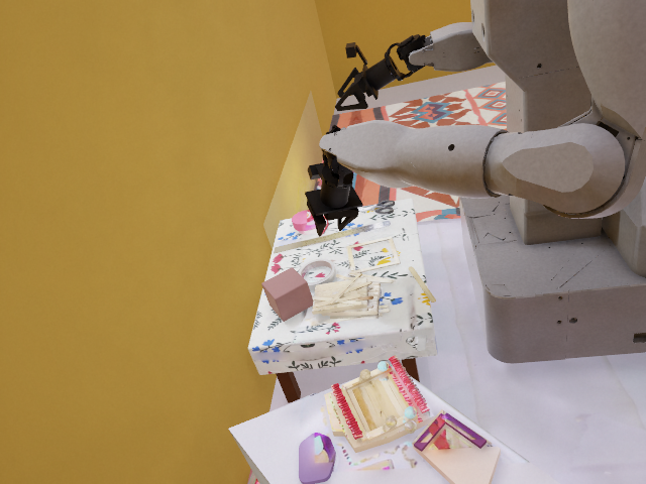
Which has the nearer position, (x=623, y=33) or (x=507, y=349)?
(x=623, y=33)

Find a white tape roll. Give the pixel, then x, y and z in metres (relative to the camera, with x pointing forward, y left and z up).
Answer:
(328, 279), at (1.191, -0.013, -0.089)

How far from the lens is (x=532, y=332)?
1.024 m

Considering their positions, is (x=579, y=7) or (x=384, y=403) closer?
(x=579, y=7)

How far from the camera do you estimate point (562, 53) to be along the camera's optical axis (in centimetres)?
86.3

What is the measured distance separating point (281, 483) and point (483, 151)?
0.558m

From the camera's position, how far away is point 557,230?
3.524 feet

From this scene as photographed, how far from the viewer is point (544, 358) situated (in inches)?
41.85

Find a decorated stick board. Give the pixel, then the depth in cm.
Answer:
(394, 415), 76.4 cm

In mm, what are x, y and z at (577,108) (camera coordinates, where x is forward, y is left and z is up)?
(913, -462, 243)

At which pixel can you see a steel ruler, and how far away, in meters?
(299,245), 1.367 meters

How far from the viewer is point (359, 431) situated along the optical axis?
0.758 meters

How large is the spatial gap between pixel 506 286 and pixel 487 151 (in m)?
0.412

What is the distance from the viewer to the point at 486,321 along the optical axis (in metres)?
1.071

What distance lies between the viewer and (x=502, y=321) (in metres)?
1.021

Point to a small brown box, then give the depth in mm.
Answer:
(286, 288), 1111 mm

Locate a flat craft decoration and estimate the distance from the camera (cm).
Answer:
[436, 443], 72.4 cm

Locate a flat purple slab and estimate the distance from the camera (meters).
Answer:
(310, 464), 0.750 meters

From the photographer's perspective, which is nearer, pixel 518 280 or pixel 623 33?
pixel 623 33

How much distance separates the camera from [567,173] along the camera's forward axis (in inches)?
23.08

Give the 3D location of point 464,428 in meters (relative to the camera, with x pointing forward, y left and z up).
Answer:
(0.725, -0.204, -0.268)

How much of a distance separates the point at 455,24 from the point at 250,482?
3.660ft

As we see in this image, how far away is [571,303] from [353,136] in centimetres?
53.3
